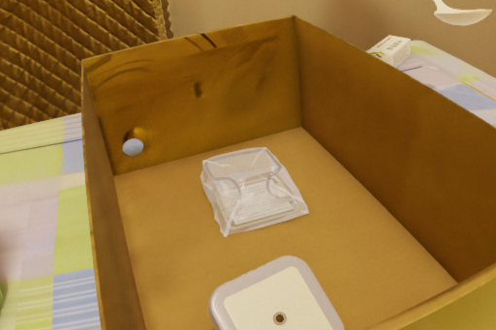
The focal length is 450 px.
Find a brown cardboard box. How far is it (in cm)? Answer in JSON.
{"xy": [452, 315], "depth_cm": 13.2}
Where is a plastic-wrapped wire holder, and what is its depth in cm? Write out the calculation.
Location: (270, 192)
Edges: (210, 201), (289, 175)
Size in pixels = sqrt((289 - 210)^2 + (201 - 175)^2) = 83 px
Physical size ≈ 7.0 cm
Depth = focal length * physical size / size in pixels = 450 * 7.0 / 83 = 38.0 cm
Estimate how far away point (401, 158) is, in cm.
31.2
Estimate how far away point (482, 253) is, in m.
0.239
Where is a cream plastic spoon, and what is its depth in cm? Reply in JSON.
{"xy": [462, 15], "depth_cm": 26.0}
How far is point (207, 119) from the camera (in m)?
0.450
